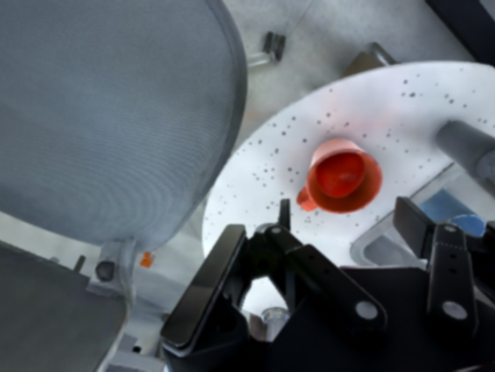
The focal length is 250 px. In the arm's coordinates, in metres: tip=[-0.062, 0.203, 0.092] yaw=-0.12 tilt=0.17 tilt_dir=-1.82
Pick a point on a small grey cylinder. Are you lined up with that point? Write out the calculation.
Small grey cylinder: pixel (478, 152)
Where the gripper would land: (336, 188)
Gap right in the image: about 0.089 m
Gap up in the image: about 0.032 m
Image right, in the arm's axes = (cos(yaw), sin(yaw)) = (cos(-0.12), sin(-0.12)) = (0.993, -0.120)
Image up, in the arm's axes = (-sin(yaw), cos(yaw)) = (0.120, 0.993)
Move = gap right * image right + gap up * image up = 0.089 * (0.993, -0.120) + 0.032 * (0.120, 0.993) = (0.092, 0.021) m
Goal = tip + move = (-0.062, 0.203) + (0.092, 0.021) = (0.030, 0.224) m
Length of the move = sqrt(0.092^2 + 0.021^2) = 0.094 m
Lined up (within 0.02 m)? 0.094 >= 0.02, so no
